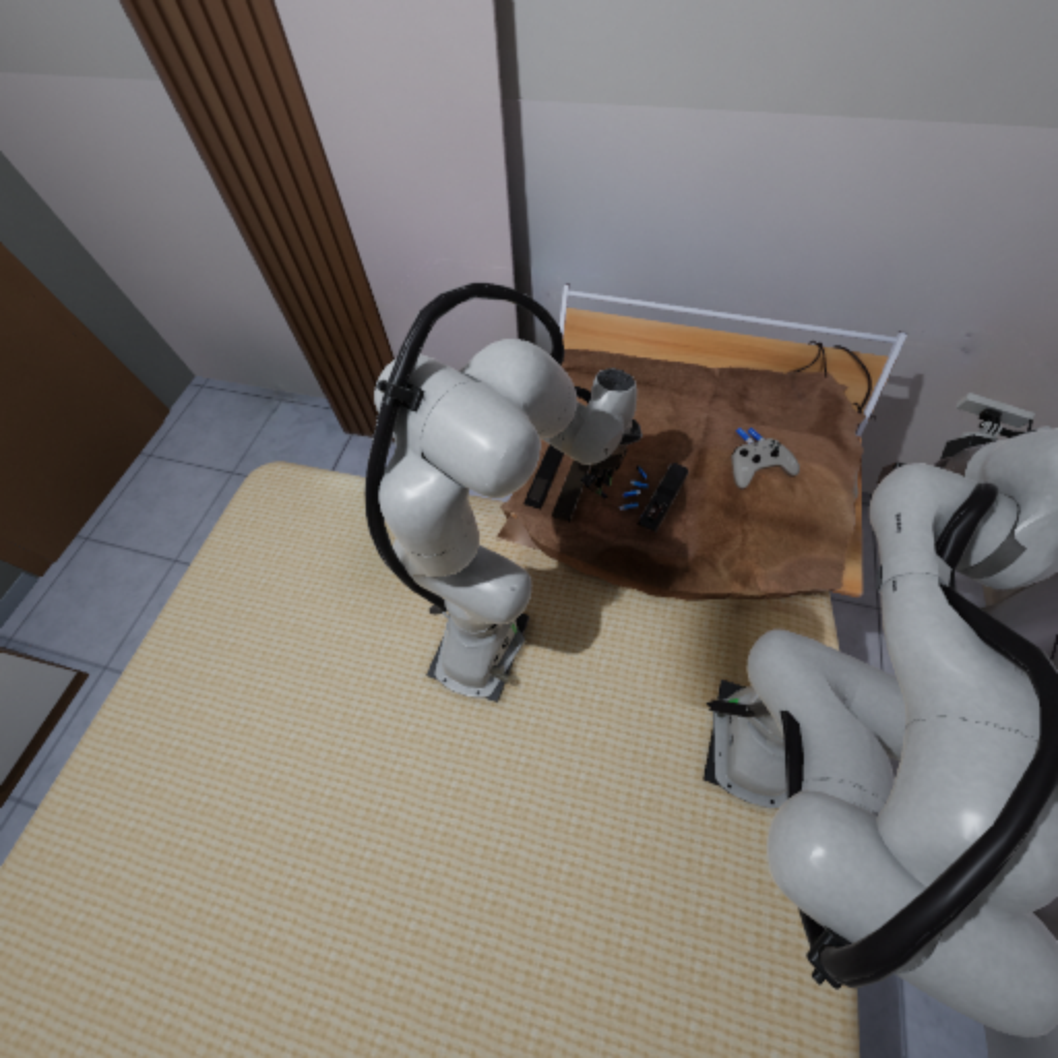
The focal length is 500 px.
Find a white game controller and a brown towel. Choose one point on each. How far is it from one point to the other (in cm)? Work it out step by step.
White game controller: pixel (780, 457), depth ~ 117.0 cm
Brown towel: pixel (800, 540), depth ~ 114.6 cm
Offset across the image ~ 19.8 cm
Depth offset = 117.0 - 114.6 = 2.4 cm
Straight-line distance = sqrt(offset across the image**2 + depth offset**2) = sqrt(19.8**2 + 2.4**2) = 19.9 cm
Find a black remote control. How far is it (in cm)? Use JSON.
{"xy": [672, 484], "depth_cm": 121.1}
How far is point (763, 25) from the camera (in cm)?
98.4
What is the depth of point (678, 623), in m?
1.137
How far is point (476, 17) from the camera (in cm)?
101.0
